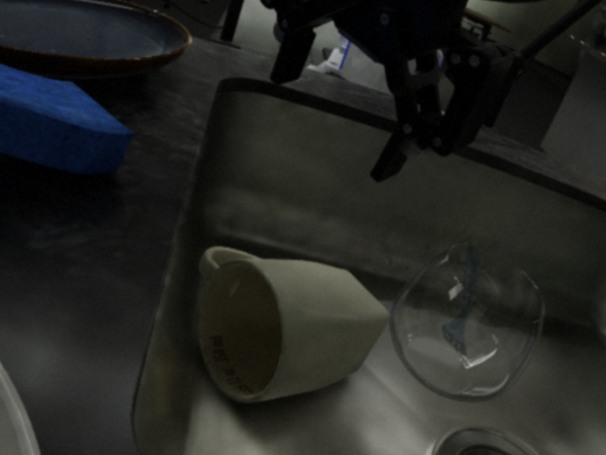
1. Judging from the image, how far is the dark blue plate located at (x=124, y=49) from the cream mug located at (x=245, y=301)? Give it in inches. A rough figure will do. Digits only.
8
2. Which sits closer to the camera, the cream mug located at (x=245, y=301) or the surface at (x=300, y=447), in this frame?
surface at (x=300, y=447)
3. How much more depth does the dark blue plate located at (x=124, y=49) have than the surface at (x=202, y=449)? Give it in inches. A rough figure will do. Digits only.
3
